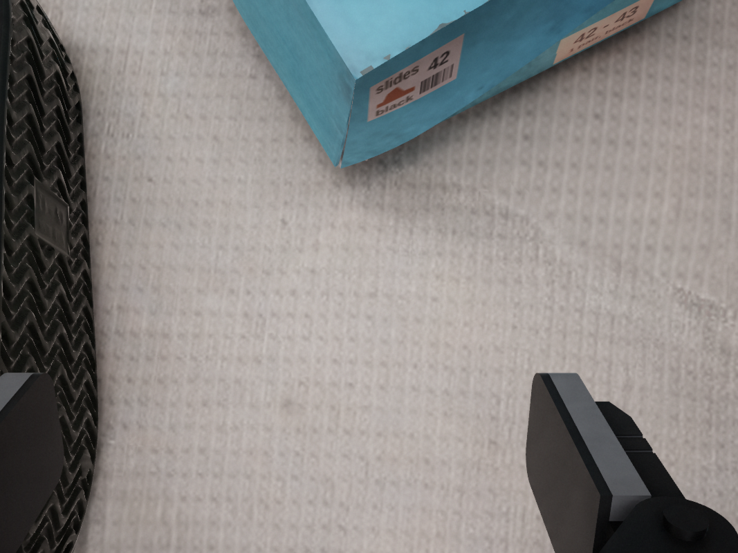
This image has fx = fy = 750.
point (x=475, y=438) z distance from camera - 14.0 inches
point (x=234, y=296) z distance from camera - 14.4 inches
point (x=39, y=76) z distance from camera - 12.7 inches
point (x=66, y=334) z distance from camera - 12.8 inches
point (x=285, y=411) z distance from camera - 14.1 inches
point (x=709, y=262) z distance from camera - 14.4 inches
